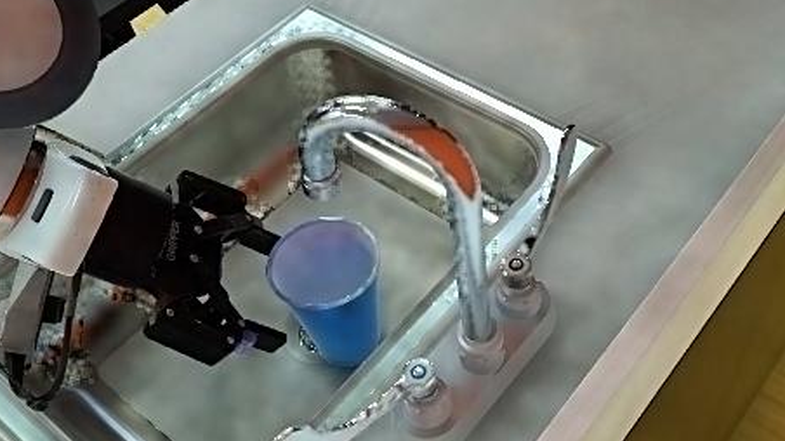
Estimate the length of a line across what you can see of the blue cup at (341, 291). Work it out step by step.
Physical span ≈ 8.2 cm
Edges: (274, 291), (378, 291)
Apparent span = 378 - 274 = 104 px
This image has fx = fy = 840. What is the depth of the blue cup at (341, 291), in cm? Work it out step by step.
Distance from the camera = focal length × physical span / apparent span = 840 × 8.2 / 104 = 66.2 cm
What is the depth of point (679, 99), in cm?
74.3
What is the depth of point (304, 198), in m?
0.854
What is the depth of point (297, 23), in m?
0.841
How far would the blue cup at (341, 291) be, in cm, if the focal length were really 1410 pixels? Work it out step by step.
Distance from the camera = focal length × physical span / apparent span = 1410 × 8.2 / 104 = 111.2 cm
